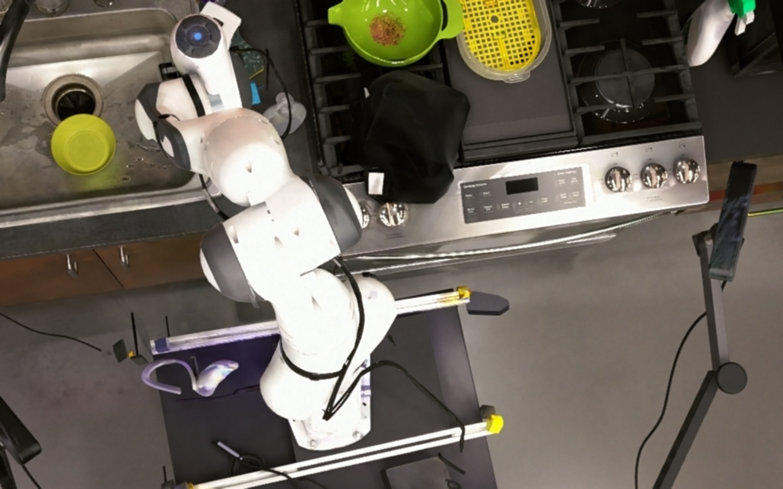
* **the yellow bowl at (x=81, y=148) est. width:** 0.12 m
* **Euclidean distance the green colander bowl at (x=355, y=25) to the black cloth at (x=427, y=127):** 0.27 m
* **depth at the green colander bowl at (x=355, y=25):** 2.15 m
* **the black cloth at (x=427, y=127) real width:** 0.21 m
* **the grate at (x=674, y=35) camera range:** 2.26 m
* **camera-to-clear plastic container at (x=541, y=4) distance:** 2.16 m
